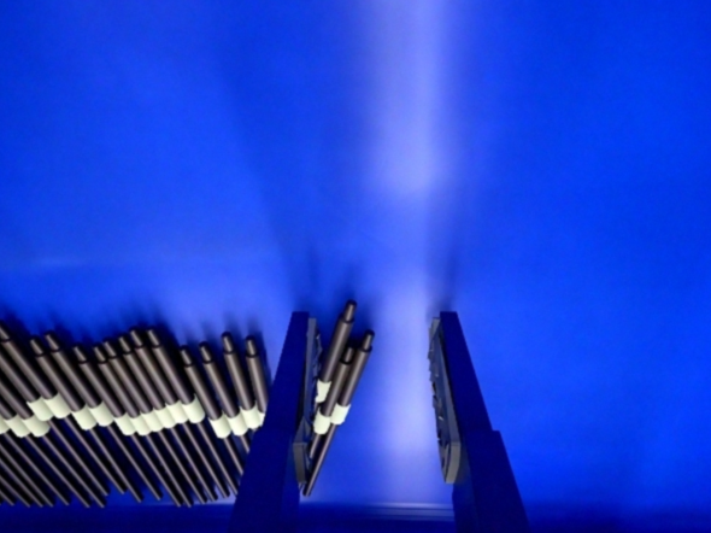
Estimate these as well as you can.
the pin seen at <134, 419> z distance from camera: 17.4cm
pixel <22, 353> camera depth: 15.8cm
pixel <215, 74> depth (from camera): 11.3cm
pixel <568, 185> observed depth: 12.6cm
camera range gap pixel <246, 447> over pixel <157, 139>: 6.0cm
